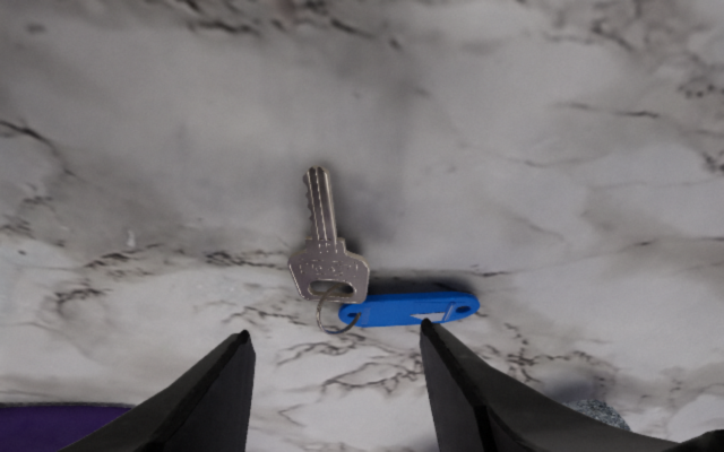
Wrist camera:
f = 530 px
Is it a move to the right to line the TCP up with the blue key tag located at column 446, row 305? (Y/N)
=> Y.
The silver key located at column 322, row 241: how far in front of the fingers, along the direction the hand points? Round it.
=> Roughly 3 centimetres.
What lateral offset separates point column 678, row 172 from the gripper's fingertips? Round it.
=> Right: 10 centimetres.
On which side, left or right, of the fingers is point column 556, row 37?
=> Right.
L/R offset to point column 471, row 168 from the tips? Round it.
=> Right: 4 centimetres.
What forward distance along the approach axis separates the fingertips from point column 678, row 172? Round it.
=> Roughly 4 centimetres.
